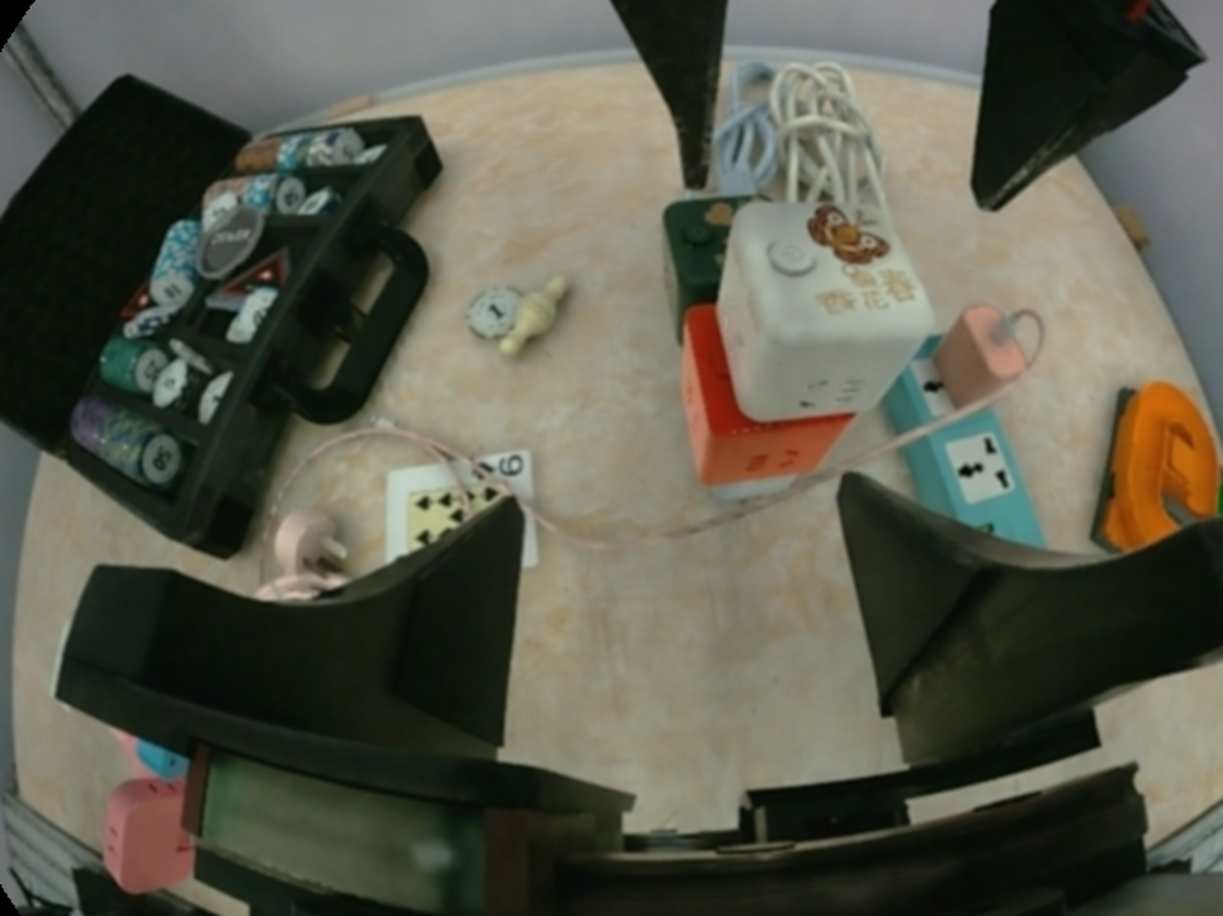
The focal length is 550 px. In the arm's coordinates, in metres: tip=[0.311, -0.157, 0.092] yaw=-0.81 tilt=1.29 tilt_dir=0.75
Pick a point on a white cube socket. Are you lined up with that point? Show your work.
White cube socket: pixel (792, 275)
Going straight down, the gripper lands at: (677, 568)
Error right in the picture: about 0.037 m
Error up in the picture: about 0.058 m
Picture right, in the arm's axes = (cos(yaw), sin(yaw)) = (cos(-0.81), sin(-0.81)) = (0.689, -0.724)
Picture up, in the arm's axes = (-sin(yaw), cos(yaw)) = (0.724, 0.689)
Move = error right * picture right + error up * picture up = 0.037 * (0.689, -0.724) + 0.058 * (0.724, 0.689) = (0.067, 0.013) m
Target = tip + move = (0.311, -0.157) + (0.067, 0.013) = (0.378, -0.144) m
Length of the move = sqrt(0.067^2 + 0.013^2) = 0.068 m
Lined up (within 0.02 m)? 0.068 >= 0.02, so no
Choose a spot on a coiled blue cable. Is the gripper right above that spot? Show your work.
Coiled blue cable: pixel (736, 181)
Going straight down, the gripper lands at: (677, 568)
Error right in the picture: about 0.049 m
Error up in the picture: about 0.232 m
Picture right, in the arm's axes = (cos(yaw), sin(yaw)) = (cos(-0.81), sin(-0.81)) = (0.689, -0.724)
Picture up, in the arm's axes = (-sin(yaw), cos(yaw)) = (0.724, 0.689)
Move = error right * picture right + error up * picture up = 0.049 * (0.689, -0.724) + 0.232 * (0.724, 0.689) = (0.202, 0.124) m
Target = tip + move = (0.311, -0.157) + (0.202, 0.124) = (0.513, -0.033) m
Length of the move = sqrt(0.202^2 + 0.124^2) = 0.237 m
Lined up (within 0.02 m)? 0.237 >= 0.02, so no
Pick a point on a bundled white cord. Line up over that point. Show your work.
Bundled white cord: pixel (803, 123)
Going straight down, the gripper lands at: (677, 568)
Error right in the picture: about 0.098 m
Error up in the picture: about 0.271 m
Picture right, in the arm's axes = (cos(yaw), sin(yaw)) = (cos(-0.81), sin(-0.81)) = (0.689, -0.724)
Picture up, in the arm's axes = (-sin(yaw), cos(yaw)) = (0.724, 0.689)
Move = error right * picture right + error up * picture up = 0.098 * (0.689, -0.724) + 0.271 * (0.724, 0.689) = (0.264, 0.116) m
Target = tip + move = (0.311, -0.157) + (0.264, 0.116) = (0.575, -0.041) m
Length of the move = sqrt(0.264^2 + 0.116^2) = 0.288 m
Lined up before moving (within 0.02 m)? 0.288 >= 0.02, so no
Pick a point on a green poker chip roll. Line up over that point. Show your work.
Green poker chip roll: pixel (127, 355)
Going straight down, the gripper lands at: (677, 568)
Error right in the picture: about -0.373 m
Error up in the picture: about 0.127 m
Picture right, in the arm's axes = (cos(yaw), sin(yaw)) = (cos(-0.81), sin(-0.81)) = (0.689, -0.724)
Picture up, in the arm's axes = (-sin(yaw), cos(yaw)) = (0.724, 0.689)
Move = error right * picture right + error up * picture up = -0.373 * (0.689, -0.724) + 0.127 * (0.724, 0.689) = (-0.165, 0.358) m
Target = tip + move = (0.311, -0.157) + (-0.165, 0.358) = (0.146, 0.201) m
Length of the move = sqrt((-0.165)^2 + 0.358^2) = 0.394 m
Lined up before moving (within 0.02 m)? 0.394 >= 0.02, so no
